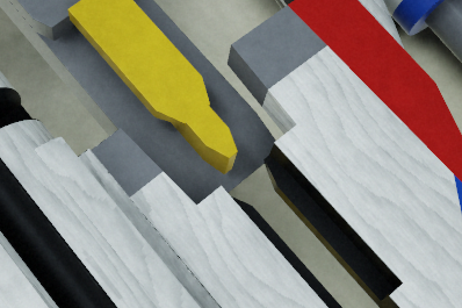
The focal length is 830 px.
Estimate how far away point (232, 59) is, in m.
0.23
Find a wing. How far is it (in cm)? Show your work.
Pixel: (383, 145)
Edge pixels: (306, 227), (445, 102)
Apparent size = sqrt((445 - 306)^2 + (227 - 102)^2) = 187 px
Physical size: about 5.1 cm
Distance = focal length * physical size / apparent size = 830 * 5.1 / 187 = 22.6 cm
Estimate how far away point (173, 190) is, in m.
0.21
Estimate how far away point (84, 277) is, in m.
0.19
